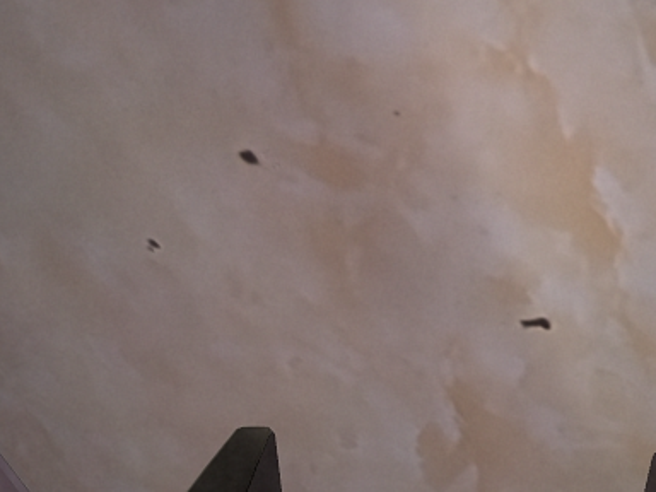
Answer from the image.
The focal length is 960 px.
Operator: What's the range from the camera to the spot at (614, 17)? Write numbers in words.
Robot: One hundred eighty millimetres.
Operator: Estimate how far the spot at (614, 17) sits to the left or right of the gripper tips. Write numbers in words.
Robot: Right: twenty-three millimetres.
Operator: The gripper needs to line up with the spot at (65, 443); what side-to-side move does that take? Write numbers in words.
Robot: Left: one hundred fifty-nine millimetres.
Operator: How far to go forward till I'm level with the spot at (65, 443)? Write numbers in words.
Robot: One hundred sixty-eight millimetres.
